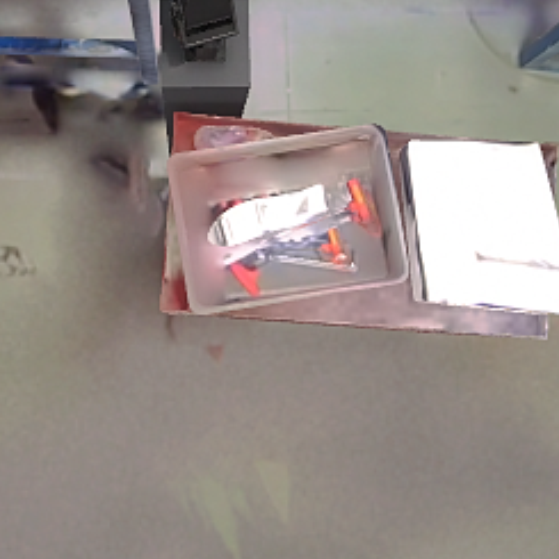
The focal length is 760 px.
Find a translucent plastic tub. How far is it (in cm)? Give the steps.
Location: (375, 256)
Edge pixels: (178, 235), (396, 200)
Span in the image = √((396 − 178)² + (235 − 200)²) = 221 px
Real span ≈ 37.5 cm
Distance from the camera = focal length × real span ÷ span in the image = 760 × 37.5 ÷ 221 = 129.0 cm
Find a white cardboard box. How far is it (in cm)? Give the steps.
Location: (475, 242)
Edge pixels: (479, 141), (497, 309)
Span in the image = √((497 − 479)² + (309 − 141)²) = 169 px
Real span ≈ 28.5 cm
Distance from the camera = focal length × real span ÷ span in the image = 760 × 28.5 ÷ 169 = 128.2 cm
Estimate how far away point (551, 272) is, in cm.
129.1
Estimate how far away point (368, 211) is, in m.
1.32
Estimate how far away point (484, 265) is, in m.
1.28
